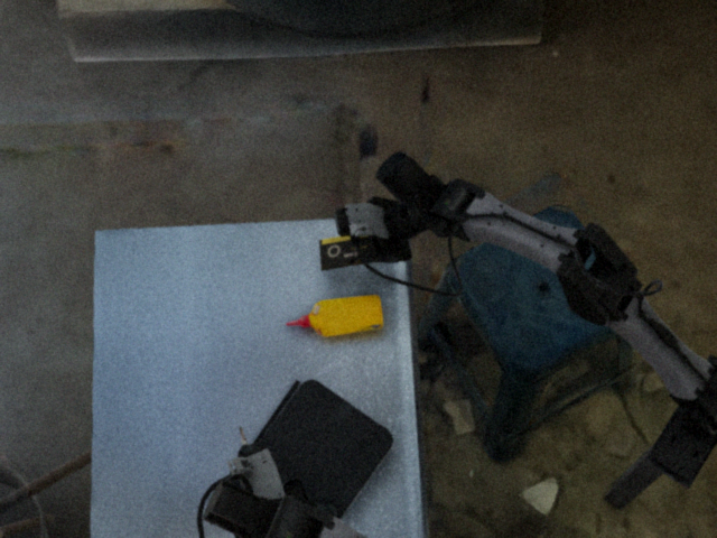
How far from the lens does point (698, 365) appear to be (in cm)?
190.9

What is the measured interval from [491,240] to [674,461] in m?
0.478

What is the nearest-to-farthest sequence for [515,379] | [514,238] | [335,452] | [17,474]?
1. [514,238]
2. [335,452]
3. [515,379]
4. [17,474]

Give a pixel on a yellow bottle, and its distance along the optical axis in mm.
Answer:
(352, 321), 2102 mm

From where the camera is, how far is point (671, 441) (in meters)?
2.047

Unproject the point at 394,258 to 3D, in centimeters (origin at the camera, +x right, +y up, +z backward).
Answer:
(5.8, 1.7, -204.6)

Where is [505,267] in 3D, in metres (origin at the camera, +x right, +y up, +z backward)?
(0.281, 0.003, -2.454)

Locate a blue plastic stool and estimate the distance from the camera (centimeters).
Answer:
[522, 323], 241.3 centimeters

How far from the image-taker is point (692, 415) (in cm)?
193.0

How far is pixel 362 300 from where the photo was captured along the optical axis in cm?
211.4

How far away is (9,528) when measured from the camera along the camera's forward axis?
2.545 meters

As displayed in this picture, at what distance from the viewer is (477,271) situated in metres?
2.453

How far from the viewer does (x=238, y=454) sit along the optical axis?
77.52 inches

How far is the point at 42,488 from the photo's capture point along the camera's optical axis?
95.31 inches

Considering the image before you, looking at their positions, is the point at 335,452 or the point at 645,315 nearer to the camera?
the point at 645,315

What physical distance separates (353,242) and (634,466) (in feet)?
2.699

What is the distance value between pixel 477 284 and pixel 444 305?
139 mm

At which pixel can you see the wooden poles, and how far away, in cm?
(22, 491), 234.4 cm

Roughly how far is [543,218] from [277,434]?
76.6 centimetres

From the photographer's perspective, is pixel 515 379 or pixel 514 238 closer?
pixel 514 238
